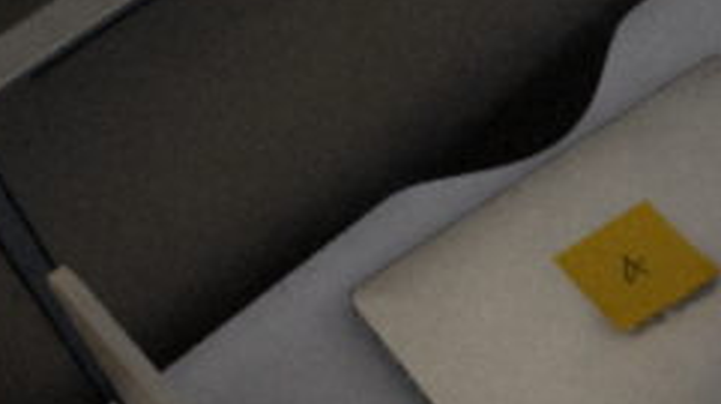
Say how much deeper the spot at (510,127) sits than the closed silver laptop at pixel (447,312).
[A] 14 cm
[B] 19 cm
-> [B]
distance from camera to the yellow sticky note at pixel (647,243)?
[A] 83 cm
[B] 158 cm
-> [A]
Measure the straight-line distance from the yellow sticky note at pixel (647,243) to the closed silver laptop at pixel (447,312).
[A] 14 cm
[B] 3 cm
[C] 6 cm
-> [A]
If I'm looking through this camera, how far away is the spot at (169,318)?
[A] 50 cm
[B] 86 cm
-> [B]
